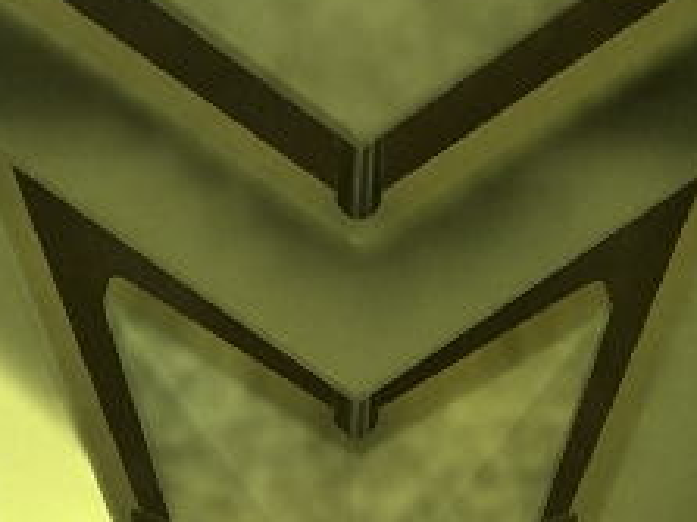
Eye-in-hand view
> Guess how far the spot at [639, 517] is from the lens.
10.1 cm
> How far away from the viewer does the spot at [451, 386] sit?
10.0 cm
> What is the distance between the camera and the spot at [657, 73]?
9.4 cm
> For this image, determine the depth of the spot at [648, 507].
10.0 cm
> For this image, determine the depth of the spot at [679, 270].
9.9 cm
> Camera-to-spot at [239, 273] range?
9.7 cm
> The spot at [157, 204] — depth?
9.6 cm
